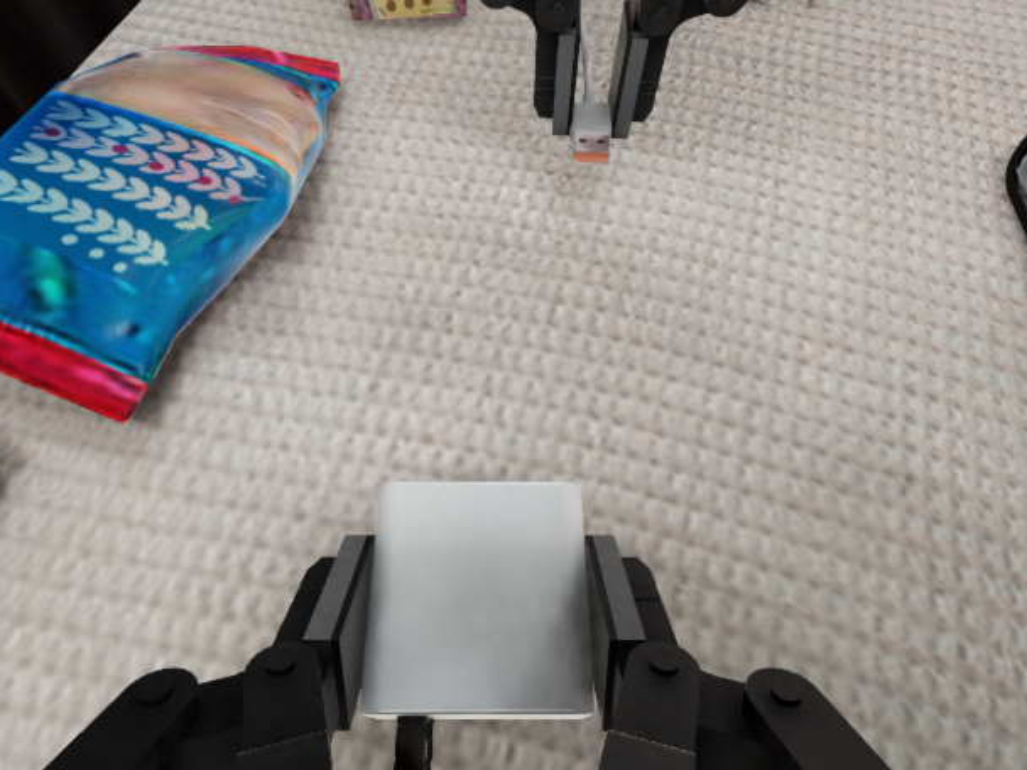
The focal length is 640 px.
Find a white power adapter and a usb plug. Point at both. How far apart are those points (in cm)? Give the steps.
White power adapter: pixel (505, 563), depth ~ 14.1 cm
Usb plug: pixel (593, 137), depth ~ 21.9 cm
Gap in the image plane ~ 12.9 cm
Depth gap = 21.9 - 14.1 = 7.8 cm
Total distance = sqrt(gap in the image plane**2 + depth gap**2) = sqrt(12.9**2 + 7.8**2) = 15.1 cm
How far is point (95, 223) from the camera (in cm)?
21.3
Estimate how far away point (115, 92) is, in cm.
24.4
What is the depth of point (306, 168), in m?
0.26
